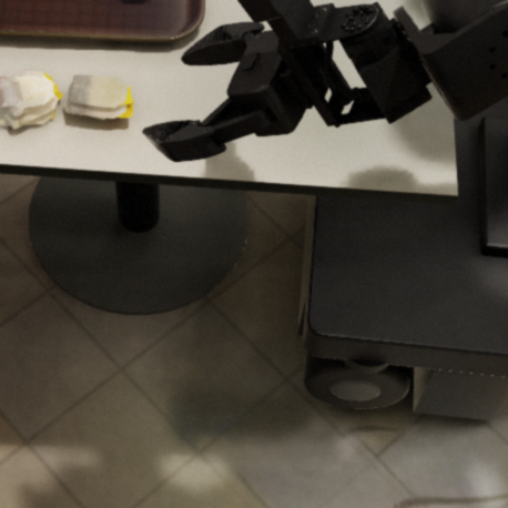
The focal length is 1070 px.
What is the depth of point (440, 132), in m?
1.179
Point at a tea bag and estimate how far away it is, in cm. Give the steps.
Position in the image: (95, 88)
Edge pixels: (71, 89), (130, 93)
Size in the image = sqrt((130 - 71)^2 + (93 - 89)^2) = 59 px
Physical size: about 6.3 cm
Depth = focal length * physical size / size in the image = 1070 * 6.3 / 59 = 114.3 cm
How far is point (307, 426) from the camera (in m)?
1.797
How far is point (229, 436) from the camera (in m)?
1.781
